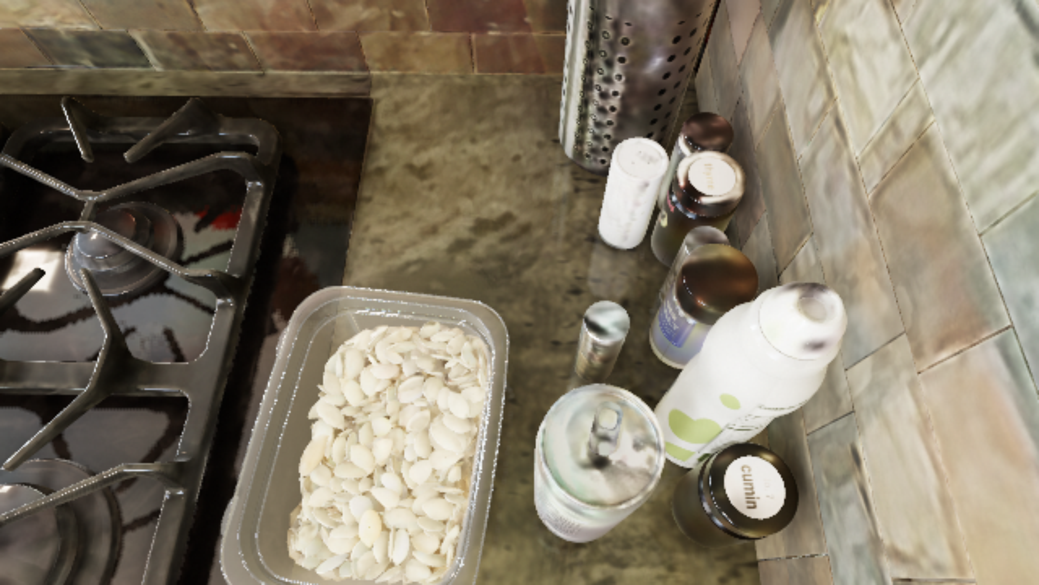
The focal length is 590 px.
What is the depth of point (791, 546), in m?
0.33
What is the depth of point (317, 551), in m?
0.35
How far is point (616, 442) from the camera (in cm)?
25.7
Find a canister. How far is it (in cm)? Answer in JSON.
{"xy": [596, 434], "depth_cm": 25.9}
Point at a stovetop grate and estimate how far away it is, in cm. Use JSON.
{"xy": [112, 376], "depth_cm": 38.2}
